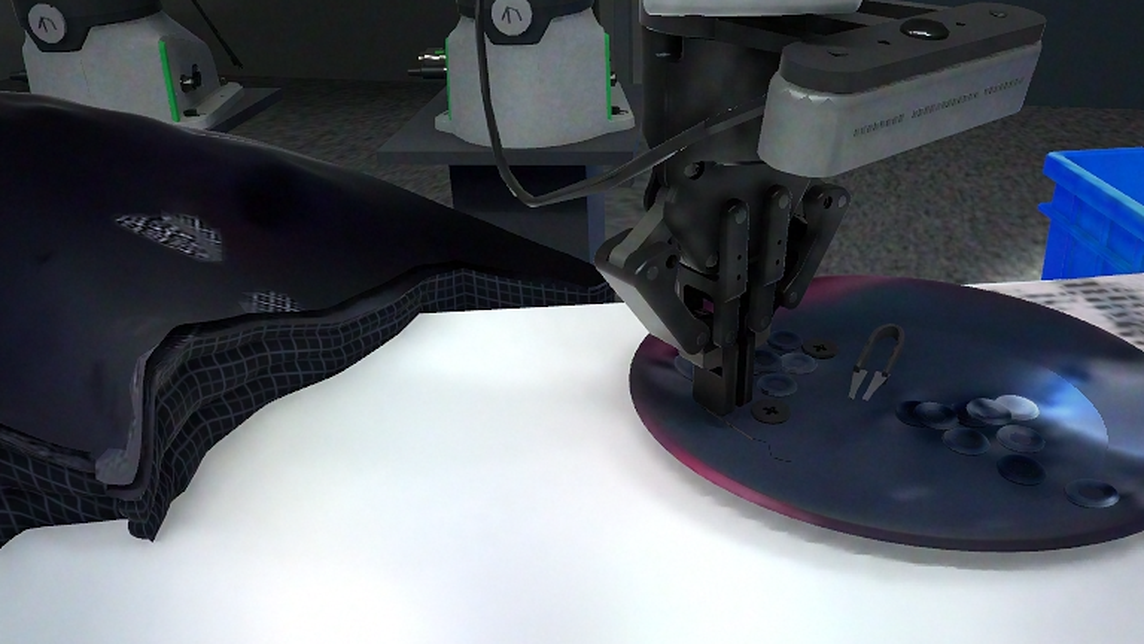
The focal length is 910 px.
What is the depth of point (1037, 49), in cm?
31.0
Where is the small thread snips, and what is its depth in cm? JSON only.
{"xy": [894, 357], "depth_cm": 46.5}
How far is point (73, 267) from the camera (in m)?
0.42
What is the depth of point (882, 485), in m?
0.39
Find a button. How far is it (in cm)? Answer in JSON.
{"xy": [1010, 442], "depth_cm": 40.5}
